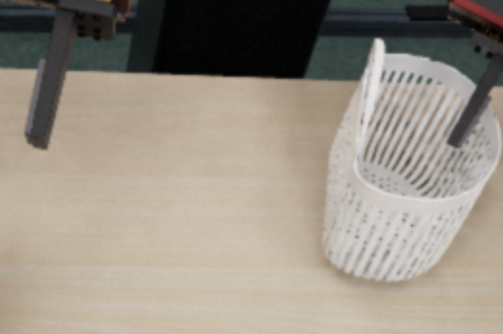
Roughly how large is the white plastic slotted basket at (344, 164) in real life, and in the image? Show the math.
Physical size ≈ 16.0 cm
Edge pixels: (365, 278), (449, 67)
Size in the image = √((449 - 365)² + (278 - 67)²) = 227 px
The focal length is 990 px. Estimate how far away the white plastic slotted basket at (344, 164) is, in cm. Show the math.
Depth = focal length · physical size / size in the image = 990 · 16.0 / 227 = 69.8 cm
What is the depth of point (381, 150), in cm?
73.6
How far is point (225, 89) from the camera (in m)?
0.779
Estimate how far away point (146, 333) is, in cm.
61.4
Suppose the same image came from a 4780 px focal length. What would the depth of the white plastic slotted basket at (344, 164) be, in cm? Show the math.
Depth = focal length · physical size / size in the image = 4780 · 16.0 / 227 = 336.9 cm
